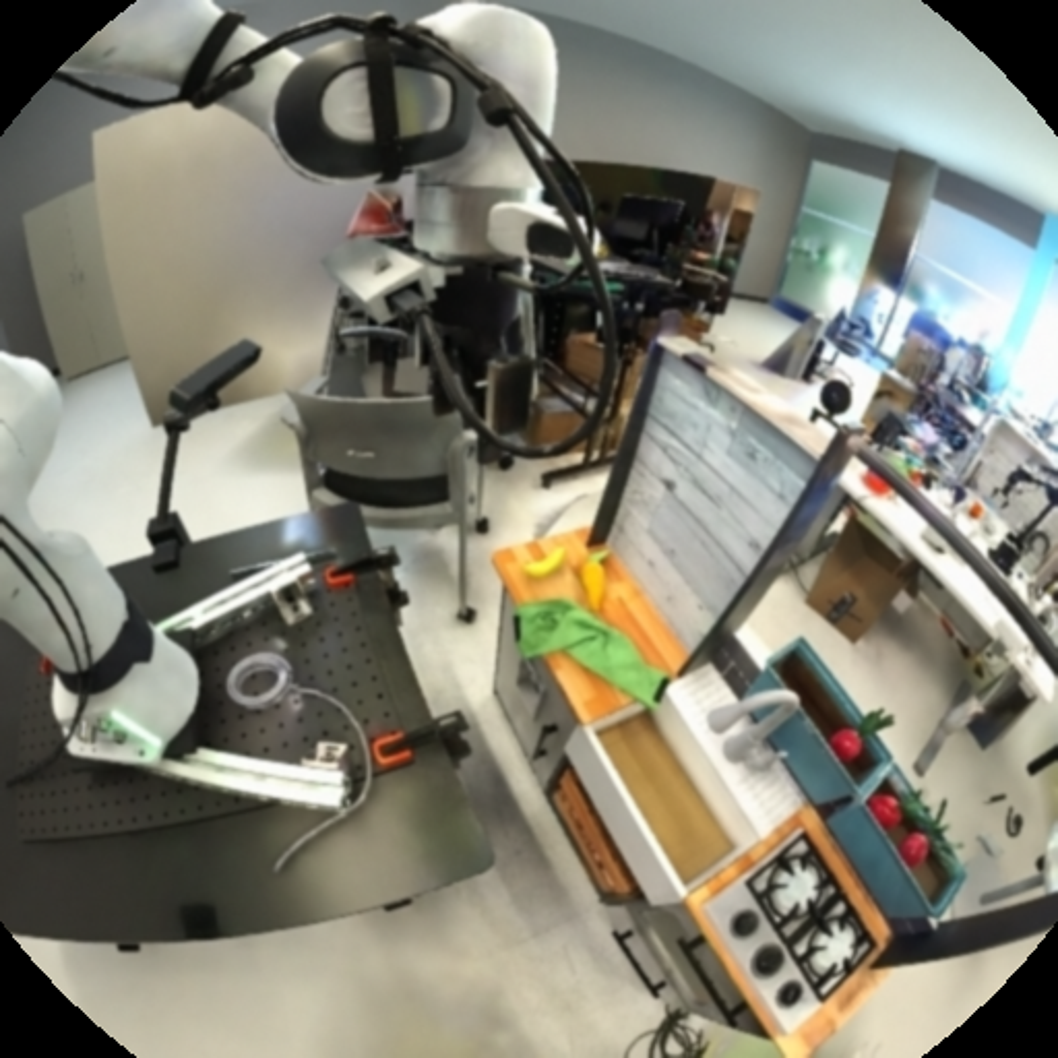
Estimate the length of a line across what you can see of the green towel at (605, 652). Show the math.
True span ≈ 30.2 cm
Edge pixels: (514, 614), (671, 680)
Span in pixels = √((671 − 514)² + (680 − 614)²) = 170 px
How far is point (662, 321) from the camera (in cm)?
62.3
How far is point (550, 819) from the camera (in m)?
1.022
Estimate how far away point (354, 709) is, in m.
0.469
